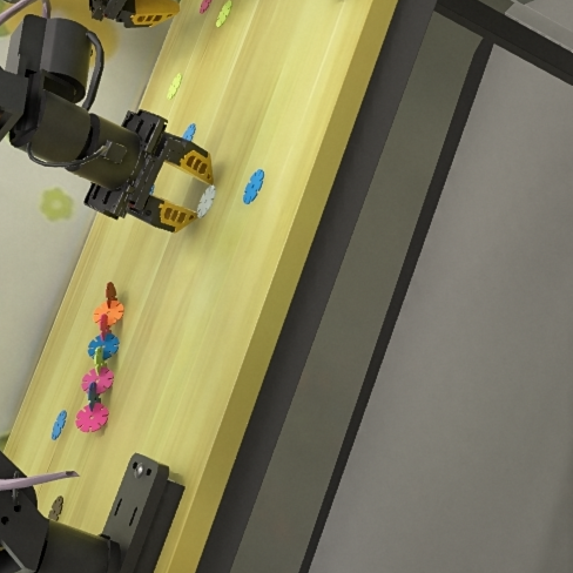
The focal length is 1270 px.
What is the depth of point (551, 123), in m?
2.158
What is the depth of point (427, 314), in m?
2.268
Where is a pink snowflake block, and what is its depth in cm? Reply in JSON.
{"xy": [89, 423], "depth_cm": 120.3}
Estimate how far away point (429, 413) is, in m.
2.131
